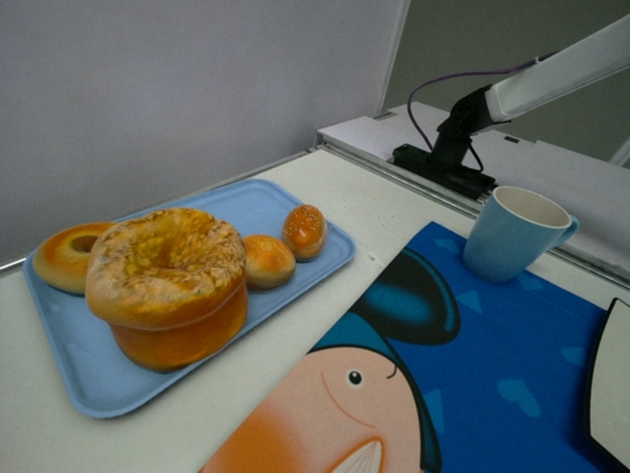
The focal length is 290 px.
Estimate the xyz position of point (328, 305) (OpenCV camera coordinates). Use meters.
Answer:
(0.015, 0.075, 0.312)

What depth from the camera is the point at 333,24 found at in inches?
22.85

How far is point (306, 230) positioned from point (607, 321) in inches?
13.93

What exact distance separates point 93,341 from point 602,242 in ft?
2.368

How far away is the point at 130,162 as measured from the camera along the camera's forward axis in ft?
1.292

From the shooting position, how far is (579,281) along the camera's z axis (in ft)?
1.326

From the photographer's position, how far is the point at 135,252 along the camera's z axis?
0.723 feet

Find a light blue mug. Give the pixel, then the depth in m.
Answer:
(530, 222), 0.302 m

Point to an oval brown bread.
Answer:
(304,245)

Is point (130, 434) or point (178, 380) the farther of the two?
point (178, 380)

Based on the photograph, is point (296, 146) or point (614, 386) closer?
point (614, 386)

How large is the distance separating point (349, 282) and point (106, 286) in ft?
0.776

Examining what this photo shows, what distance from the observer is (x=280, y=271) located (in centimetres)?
29.5

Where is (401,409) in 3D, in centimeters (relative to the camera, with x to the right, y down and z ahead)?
(7.2, 14.4, 23.9)

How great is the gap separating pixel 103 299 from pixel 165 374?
0.089 meters

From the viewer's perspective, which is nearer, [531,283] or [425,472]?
[425,472]

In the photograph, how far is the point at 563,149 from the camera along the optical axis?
86.2 cm

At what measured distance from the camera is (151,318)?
18.6 centimetres

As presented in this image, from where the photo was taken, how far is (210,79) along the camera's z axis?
430 millimetres
